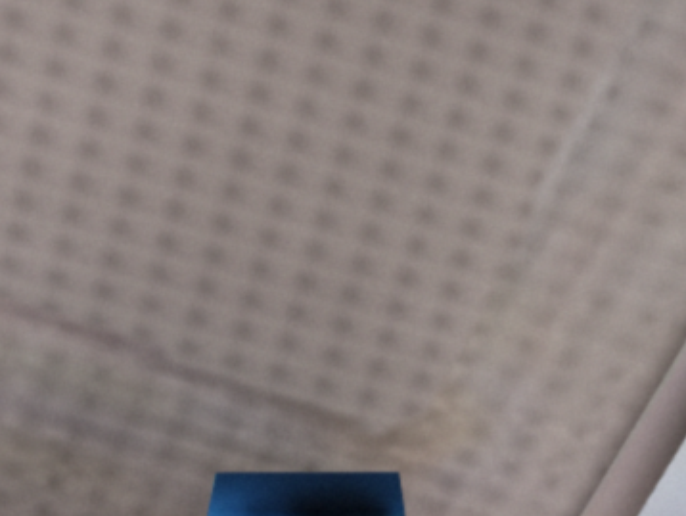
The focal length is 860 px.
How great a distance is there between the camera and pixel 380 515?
0.127m

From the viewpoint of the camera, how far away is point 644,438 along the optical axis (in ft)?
0.685

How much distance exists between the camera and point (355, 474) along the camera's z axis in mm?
136

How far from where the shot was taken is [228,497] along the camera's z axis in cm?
13.0

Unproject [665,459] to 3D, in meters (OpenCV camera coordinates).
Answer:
(0.074, 0.046, 0.196)

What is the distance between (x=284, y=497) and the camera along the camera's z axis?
0.130 metres

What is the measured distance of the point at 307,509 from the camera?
127 mm

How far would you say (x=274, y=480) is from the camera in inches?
5.28

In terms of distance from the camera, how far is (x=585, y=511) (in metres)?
0.218

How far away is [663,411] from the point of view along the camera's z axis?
0.679ft
